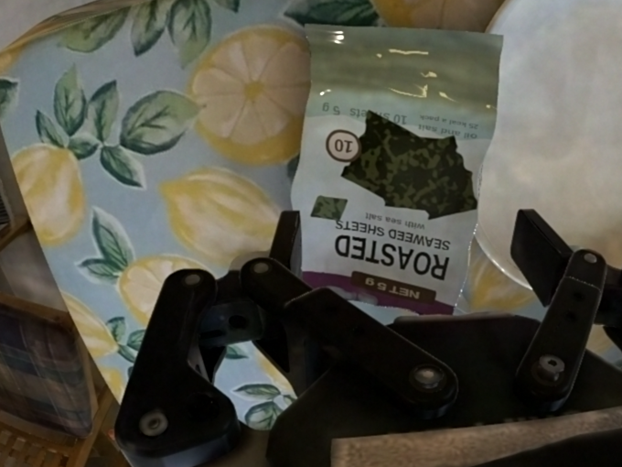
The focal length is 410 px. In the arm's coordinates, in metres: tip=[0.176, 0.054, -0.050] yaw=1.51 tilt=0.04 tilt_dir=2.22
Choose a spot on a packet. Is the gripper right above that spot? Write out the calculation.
Packet: at (410, 152)
Where the gripper would land: (400, 201)
Gap right in the image ≈ 0.003 m
Gap up in the image ≈ 0.023 m
Image right, in the arm's axes = (cos(yaw), sin(yaw)) = (cos(1.51), sin(1.51)) = (0.061, 0.998)
Image up, in the arm's axes = (-sin(yaw), cos(yaw)) = (-0.998, 0.061)
Move = gap right × image right + gap up × image up = 0.003 × (0.061, 0.998) + 0.023 × (-0.998, 0.061) = (-0.023, 0.004) m
Target = tip + move = (0.176, 0.054) + (-0.023, 0.004) = (0.153, 0.058) m
Distance to move = √((-0.023)² + 0.004²) = 0.023 m
Lined up (within 0.02 m)? 0.023 ≥ 0.02, so no
